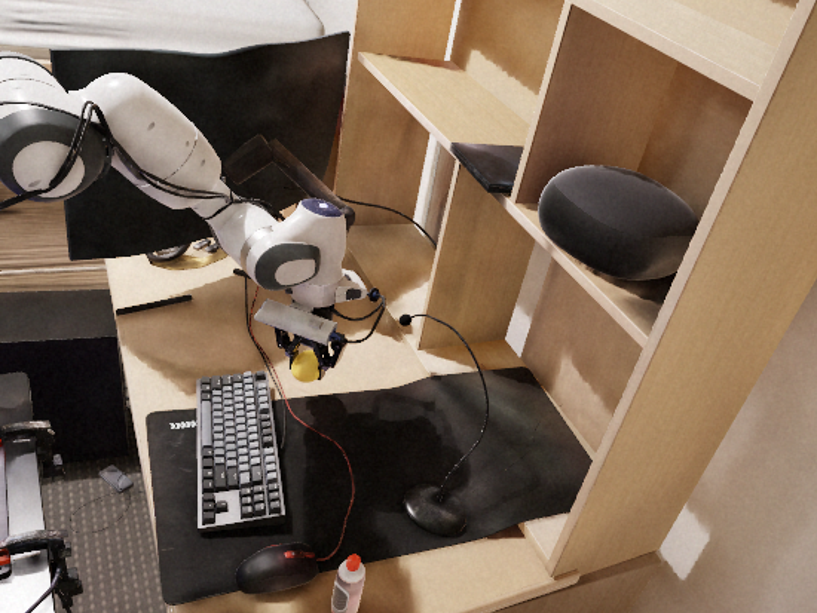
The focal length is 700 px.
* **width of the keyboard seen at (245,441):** 130 millimeters
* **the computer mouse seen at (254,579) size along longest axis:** 120 millimeters
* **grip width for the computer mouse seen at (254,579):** 67 millimeters
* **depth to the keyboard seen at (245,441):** 1226 millimeters
